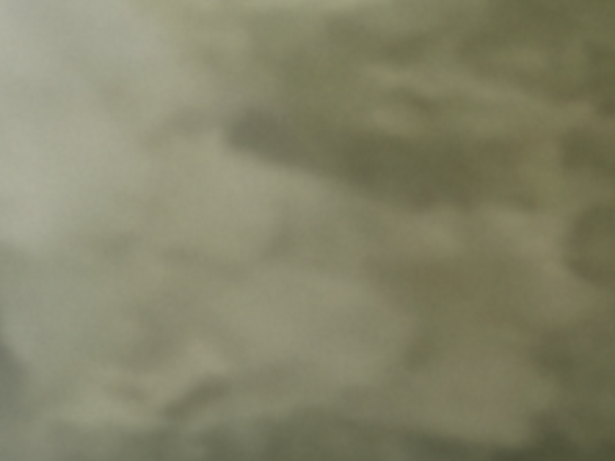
**What's the depth to point (x=541, y=17)?**
2.12m

**please estimate depth for point (x=329, y=167)**
2.01m

**Estimate the camera's range to point (x=31, y=374).**
1.88m

**How far away does point (x=177, y=59) sit from the point where this was shot?**
2.07m

**Tell me how far it is between point (x=506, y=131) and point (x=329, y=167).**
0.10m

**Along the viewing direction, how far away is point (x=310, y=437)?**
1.87m

